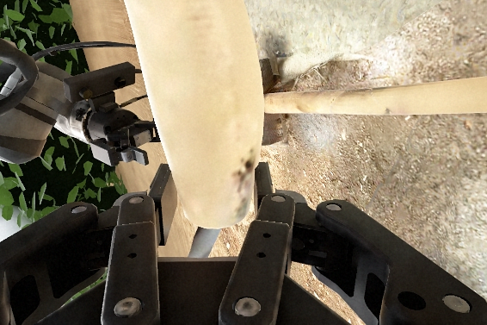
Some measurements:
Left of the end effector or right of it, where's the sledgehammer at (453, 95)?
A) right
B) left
A)
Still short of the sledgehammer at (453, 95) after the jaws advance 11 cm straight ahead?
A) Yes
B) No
A)
